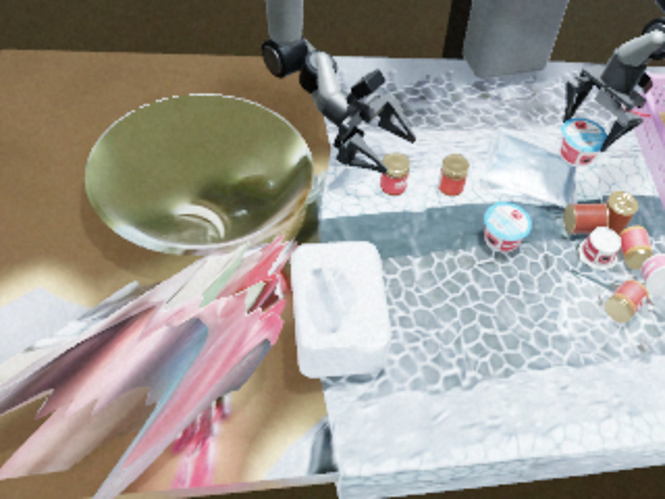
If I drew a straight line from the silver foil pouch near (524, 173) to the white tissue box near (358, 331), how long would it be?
19.2 inches.
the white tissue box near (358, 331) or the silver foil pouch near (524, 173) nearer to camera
The white tissue box.
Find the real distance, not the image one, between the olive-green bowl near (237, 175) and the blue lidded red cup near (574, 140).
22.6 inches.
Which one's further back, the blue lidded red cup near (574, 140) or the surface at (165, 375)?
The blue lidded red cup near (574, 140).
